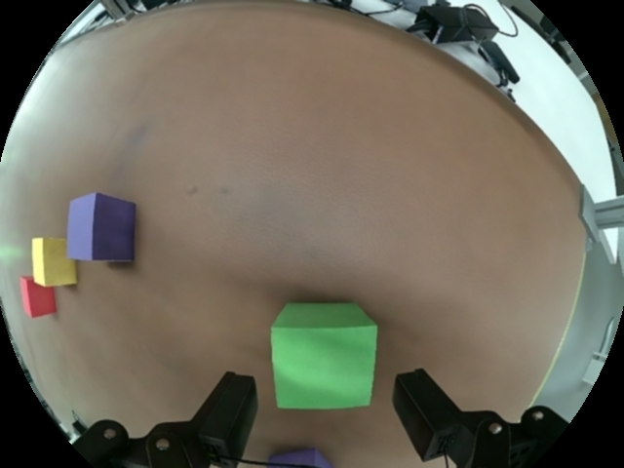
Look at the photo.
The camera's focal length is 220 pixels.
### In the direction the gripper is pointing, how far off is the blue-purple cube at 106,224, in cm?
3.4

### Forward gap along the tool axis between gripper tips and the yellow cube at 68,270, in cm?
6.2

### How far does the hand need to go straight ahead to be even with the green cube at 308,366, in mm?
12

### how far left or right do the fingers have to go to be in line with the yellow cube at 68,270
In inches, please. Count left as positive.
13.3

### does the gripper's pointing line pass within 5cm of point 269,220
No

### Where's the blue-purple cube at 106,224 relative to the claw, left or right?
left

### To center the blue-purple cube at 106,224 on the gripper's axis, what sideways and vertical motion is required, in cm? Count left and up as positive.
(19.4, 9.1)

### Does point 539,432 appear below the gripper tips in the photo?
Yes

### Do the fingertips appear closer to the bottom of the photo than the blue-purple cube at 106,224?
Yes

